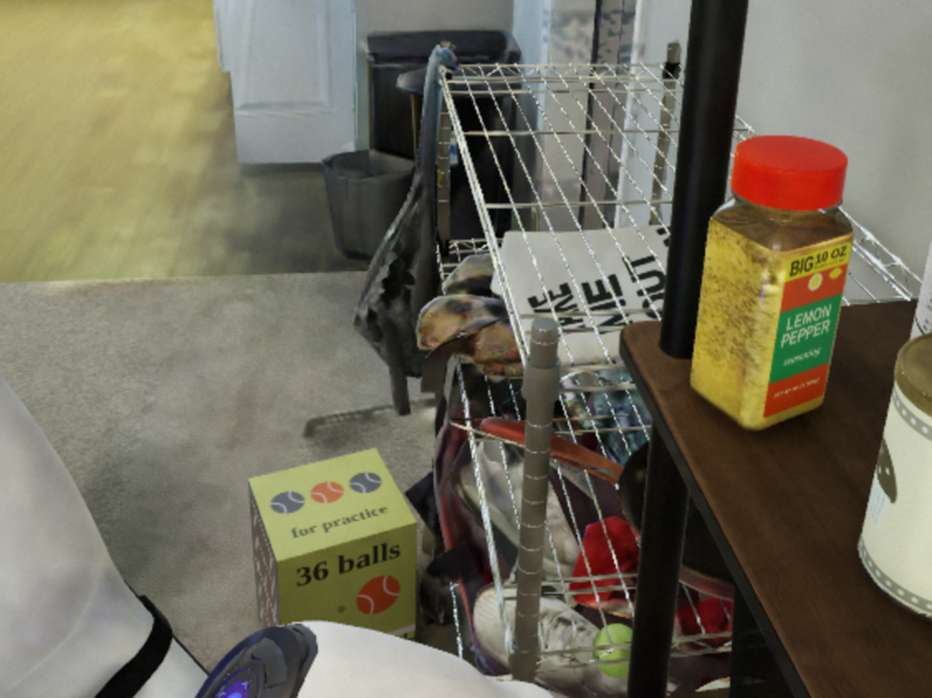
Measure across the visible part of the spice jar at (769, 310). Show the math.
True size: about 7.3 cm
Endpoints: (698, 302), (839, 319)
Size in pixels = sqrt((839 - 698)^2 + (319 - 302)^2) = 142 px
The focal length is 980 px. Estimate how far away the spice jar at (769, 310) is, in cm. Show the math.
Distance = focal length * true size / size in pixels = 980 * 7.3 / 142 = 50.4 cm
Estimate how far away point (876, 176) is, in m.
1.07
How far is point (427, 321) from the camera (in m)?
1.35
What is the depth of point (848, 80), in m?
1.12
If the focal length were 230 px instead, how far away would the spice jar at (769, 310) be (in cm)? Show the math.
Distance = focal length * true size / size in pixels = 230 * 7.3 / 142 = 11.8 cm
